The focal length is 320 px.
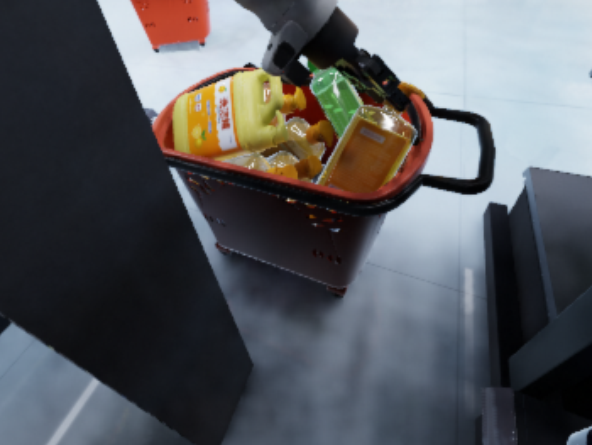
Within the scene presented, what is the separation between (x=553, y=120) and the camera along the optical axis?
1064 mm

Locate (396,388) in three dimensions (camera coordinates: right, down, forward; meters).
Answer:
(0.160, 0.259, 0.651)

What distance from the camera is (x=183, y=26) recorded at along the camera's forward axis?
152.1 centimetres

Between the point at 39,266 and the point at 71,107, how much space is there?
0.095 metres

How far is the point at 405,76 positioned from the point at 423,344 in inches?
41.26

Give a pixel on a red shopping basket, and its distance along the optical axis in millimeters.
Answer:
[269,239], 645 millimeters

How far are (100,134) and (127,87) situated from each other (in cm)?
3.8

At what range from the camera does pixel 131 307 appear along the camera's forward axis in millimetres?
273

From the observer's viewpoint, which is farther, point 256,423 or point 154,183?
point 256,423

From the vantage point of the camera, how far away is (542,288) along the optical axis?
59.4 centimetres

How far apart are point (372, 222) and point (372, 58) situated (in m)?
0.250

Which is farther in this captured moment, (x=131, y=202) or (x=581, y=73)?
(x=581, y=73)

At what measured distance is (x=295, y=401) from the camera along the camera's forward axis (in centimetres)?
64.0

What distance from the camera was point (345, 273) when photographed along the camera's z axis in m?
0.647

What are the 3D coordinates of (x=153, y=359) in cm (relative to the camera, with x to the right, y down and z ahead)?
(-14.3, 12.0, 33.0)

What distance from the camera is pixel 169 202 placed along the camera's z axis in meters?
0.277

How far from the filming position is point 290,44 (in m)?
0.364

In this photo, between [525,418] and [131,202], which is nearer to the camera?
[131,202]

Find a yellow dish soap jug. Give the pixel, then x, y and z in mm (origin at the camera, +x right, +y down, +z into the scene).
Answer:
(205, 117), at (-168, -198, 528)
